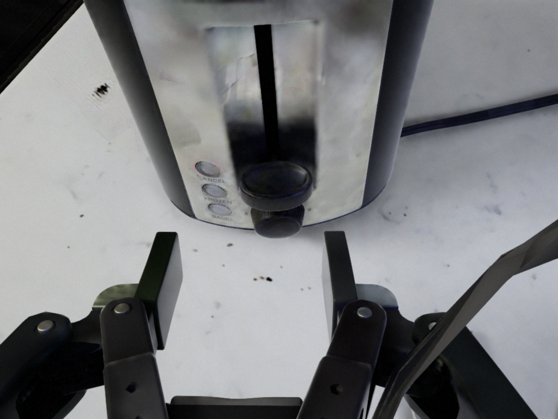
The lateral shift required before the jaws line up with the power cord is 108 millimetres right.
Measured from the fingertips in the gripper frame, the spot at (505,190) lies 157 millimetres right, 51 millimetres down and 135 millimetres forward.
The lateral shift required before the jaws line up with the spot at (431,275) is 101 millimetres right.
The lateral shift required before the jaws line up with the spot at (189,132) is 31 millimetres left.
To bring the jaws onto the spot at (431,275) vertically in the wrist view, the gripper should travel 82 millimetres down.
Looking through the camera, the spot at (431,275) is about 299 millimetres away.
